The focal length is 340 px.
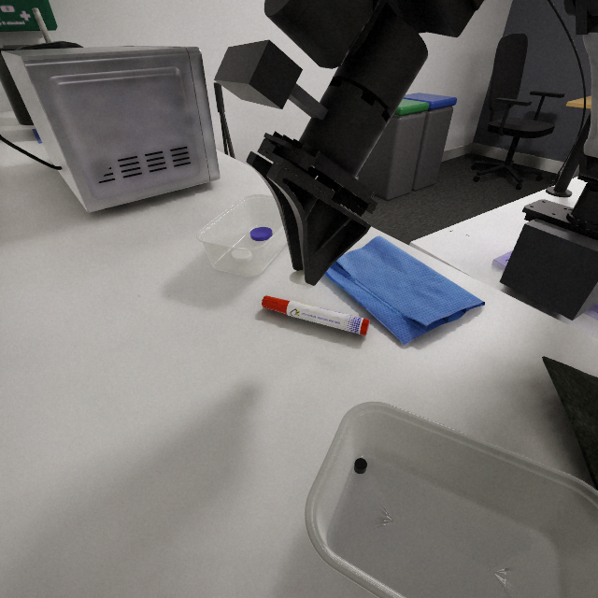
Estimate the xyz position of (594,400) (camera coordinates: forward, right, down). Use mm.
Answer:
(303, 265, 91)

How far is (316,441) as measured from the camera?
0.964ft

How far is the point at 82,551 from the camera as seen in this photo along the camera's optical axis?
9.23 inches

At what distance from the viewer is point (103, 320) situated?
0.424 metres

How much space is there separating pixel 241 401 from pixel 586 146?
60.2cm

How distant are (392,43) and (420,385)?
290mm

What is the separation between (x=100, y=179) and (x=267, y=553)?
0.651 m

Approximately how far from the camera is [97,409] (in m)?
0.323

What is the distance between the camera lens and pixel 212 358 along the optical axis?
0.371m

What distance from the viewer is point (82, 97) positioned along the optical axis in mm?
549

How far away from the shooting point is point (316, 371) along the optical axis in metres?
0.354

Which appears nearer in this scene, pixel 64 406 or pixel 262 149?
pixel 262 149

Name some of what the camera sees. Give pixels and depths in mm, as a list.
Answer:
- grey microwave (125, 103): 588 mm
- white marker (310, 310): 402 mm
- blue cloth (395, 276): 473 mm

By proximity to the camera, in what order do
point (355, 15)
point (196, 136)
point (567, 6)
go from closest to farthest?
point (355, 15), point (567, 6), point (196, 136)

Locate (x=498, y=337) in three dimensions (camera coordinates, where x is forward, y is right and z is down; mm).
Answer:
(387, 228, 44)

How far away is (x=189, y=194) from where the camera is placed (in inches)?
29.29

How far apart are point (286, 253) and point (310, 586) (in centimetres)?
41.4

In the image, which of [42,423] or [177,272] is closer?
[42,423]
